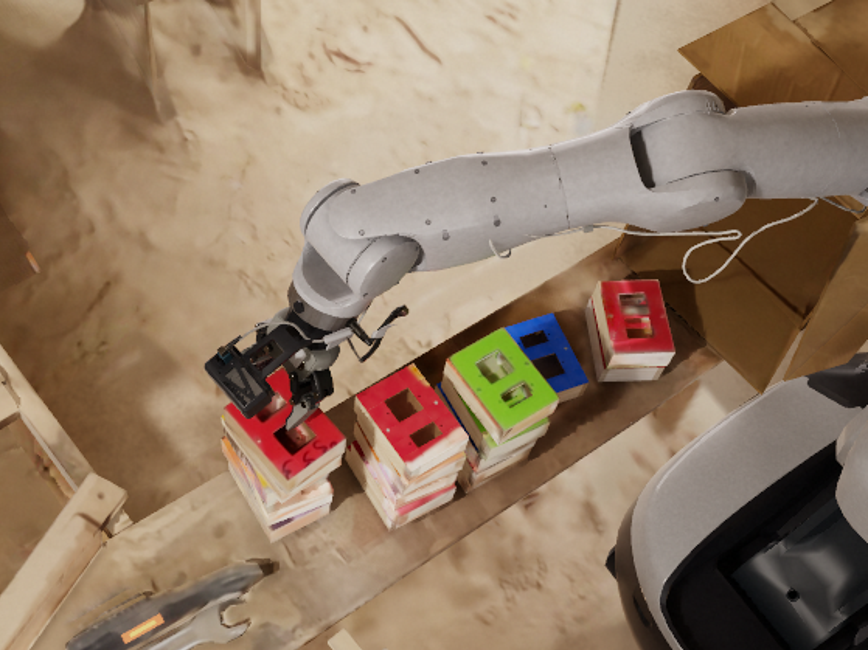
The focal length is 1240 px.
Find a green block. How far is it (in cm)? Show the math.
Location: (517, 402)
Opposite edges: (471, 344), (531, 424)
Size in the image = √((531 - 471)² + (424 - 344)²) = 100 px
True size ≈ 11.7 cm
Distance = focal length × true size / size in the image = 1240 × 11.7 / 100 = 145.1 cm
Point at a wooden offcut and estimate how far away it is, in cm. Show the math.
Location: (31, 584)
Opposite edges: (27, 557), (59, 581)
Size in the image = √((59 - 27)² + (581 - 557)²) = 40 px
True size ≈ 4.9 cm
Distance = focal length × true size / size in the image = 1240 × 4.9 / 40 = 151.9 cm
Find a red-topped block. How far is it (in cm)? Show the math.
Location: (412, 444)
Opposite edges: (381, 381), (441, 465)
Size in the image = √((441 - 381)² + (465 - 381)²) = 103 px
True size ≈ 11.7 cm
Distance = focal length × true size / size in the image = 1240 × 11.7 / 103 = 140.9 cm
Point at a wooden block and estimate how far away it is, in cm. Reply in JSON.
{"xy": [435, 473], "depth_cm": 141.9}
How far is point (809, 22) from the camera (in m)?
1.461
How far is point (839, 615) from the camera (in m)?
2.051
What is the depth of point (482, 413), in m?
1.426
